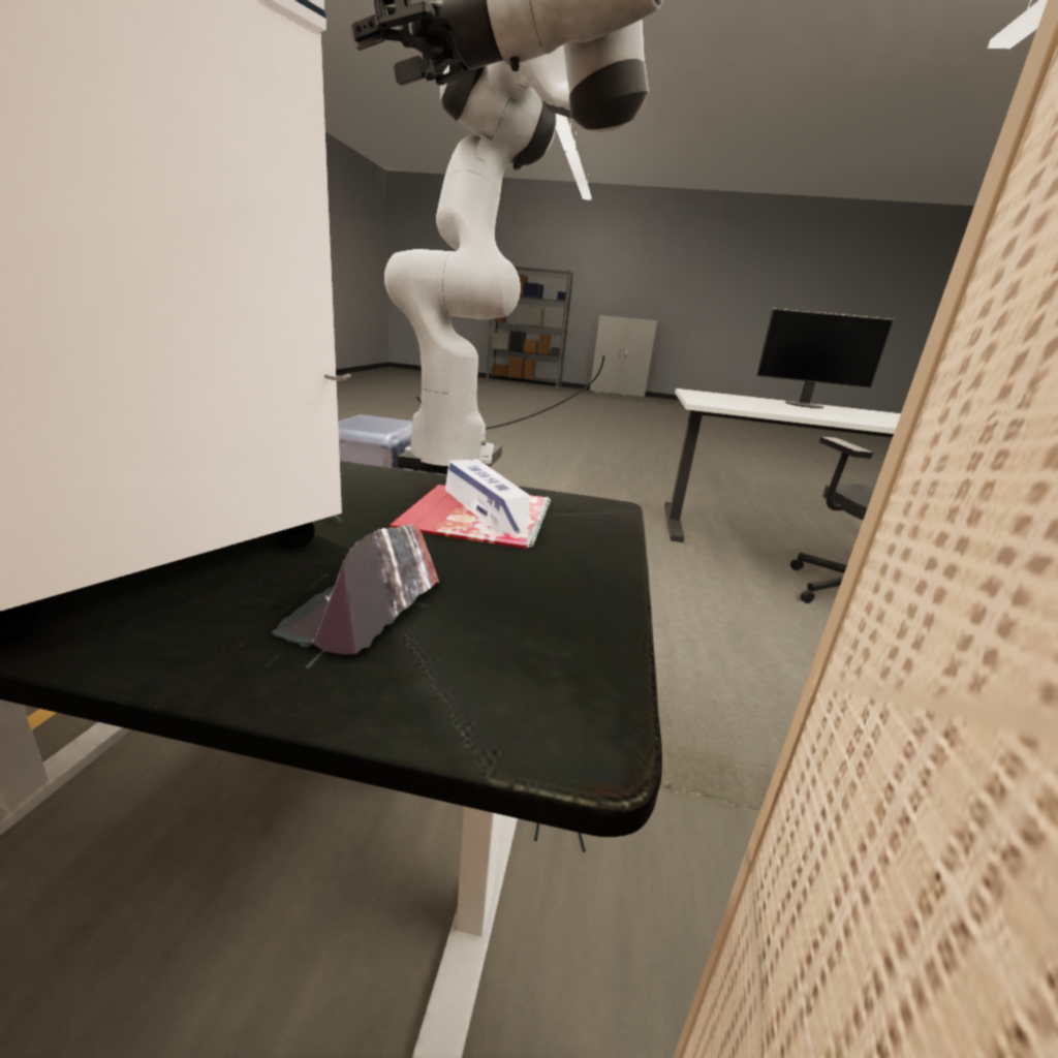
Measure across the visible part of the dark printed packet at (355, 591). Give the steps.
True span ~ 6.9 cm
Endpoints: (338, 573), (385, 623)
Apparent span = sqrt((385 - 338)**2 + (623 - 573)**2) = 69 px
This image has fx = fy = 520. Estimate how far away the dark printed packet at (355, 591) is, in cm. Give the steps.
Depth = focal length * true span / apparent span = 520 * 6.9 / 69 = 52.0 cm
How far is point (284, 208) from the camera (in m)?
0.52
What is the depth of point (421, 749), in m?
0.39
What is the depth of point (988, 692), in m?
0.18
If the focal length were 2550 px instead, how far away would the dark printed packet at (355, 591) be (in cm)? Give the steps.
Depth = focal length * true span / apparent span = 2550 * 6.9 / 69 = 255.0 cm
